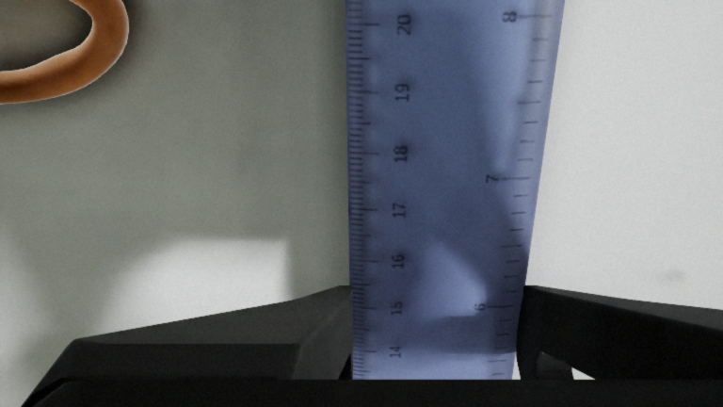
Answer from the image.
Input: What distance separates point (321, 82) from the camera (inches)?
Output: 5.4 in.
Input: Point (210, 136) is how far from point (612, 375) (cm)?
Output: 8.9 cm.
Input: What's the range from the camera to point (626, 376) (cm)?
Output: 8.2 cm.
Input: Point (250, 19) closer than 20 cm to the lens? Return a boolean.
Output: True
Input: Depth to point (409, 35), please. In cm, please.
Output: 10.3 cm.
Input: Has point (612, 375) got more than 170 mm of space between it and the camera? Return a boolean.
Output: False
